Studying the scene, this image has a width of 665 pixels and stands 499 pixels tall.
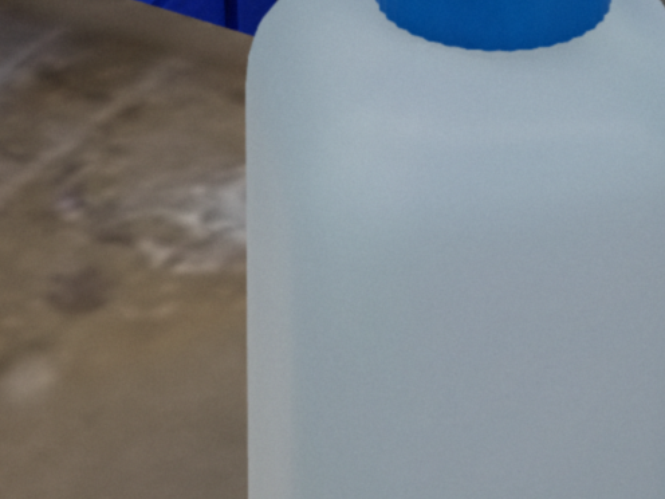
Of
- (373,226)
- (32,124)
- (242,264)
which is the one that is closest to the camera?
(373,226)

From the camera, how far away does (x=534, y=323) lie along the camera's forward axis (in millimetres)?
387

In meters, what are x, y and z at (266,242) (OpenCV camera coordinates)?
(-0.009, -0.001, 0.412)

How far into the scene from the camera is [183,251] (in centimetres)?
67.8

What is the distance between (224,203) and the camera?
0.694 metres

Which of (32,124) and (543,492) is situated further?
(32,124)

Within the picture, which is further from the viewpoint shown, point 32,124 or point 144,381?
point 32,124

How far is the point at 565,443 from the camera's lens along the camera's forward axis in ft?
1.303

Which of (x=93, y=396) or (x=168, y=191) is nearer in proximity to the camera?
(x=93, y=396)

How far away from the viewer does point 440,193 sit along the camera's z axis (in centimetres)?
37.7

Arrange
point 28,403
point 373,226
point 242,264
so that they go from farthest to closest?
point 242,264
point 28,403
point 373,226

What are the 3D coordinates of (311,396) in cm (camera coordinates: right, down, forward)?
(-0.3, 1.8, 39.5)

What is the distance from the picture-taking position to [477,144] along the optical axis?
378mm

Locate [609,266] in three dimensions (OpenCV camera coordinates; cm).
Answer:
(3.4, 0.2, 38.4)

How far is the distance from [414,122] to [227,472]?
0.242 meters

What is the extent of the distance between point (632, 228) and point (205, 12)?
1559 mm

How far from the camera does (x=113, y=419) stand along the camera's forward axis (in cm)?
62.7

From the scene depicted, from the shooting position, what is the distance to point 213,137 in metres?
0.718

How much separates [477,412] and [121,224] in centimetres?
30.3

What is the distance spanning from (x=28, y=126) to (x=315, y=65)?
336 millimetres

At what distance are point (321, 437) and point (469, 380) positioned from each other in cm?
2.1

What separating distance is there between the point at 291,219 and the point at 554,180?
33 millimetres

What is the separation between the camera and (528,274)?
15.08 inches
